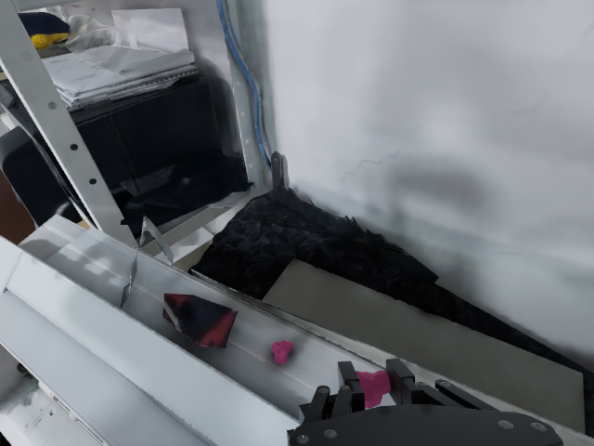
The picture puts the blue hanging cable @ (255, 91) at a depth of 20.8 inches.
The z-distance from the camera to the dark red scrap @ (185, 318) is 9.5 inches.
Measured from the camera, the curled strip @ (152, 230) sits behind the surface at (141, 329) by 1.4 inches.
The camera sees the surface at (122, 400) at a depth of 8.4 inches.
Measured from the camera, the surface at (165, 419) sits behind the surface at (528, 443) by 3.8 inches.
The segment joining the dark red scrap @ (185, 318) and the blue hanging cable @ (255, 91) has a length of 15.8 inches.
